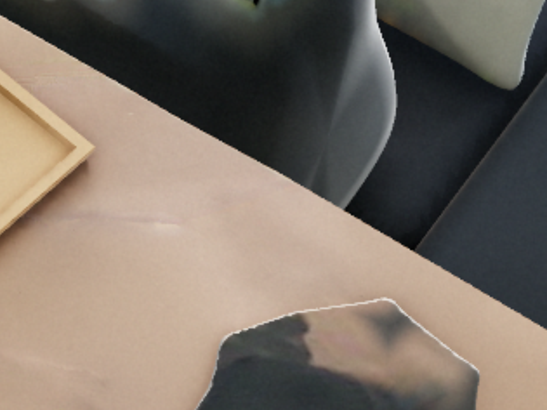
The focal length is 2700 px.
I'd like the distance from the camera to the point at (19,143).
approximately 2.38 m
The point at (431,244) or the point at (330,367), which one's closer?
the point at (330,367)
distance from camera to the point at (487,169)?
approximately 2.99 m
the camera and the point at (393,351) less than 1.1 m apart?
no
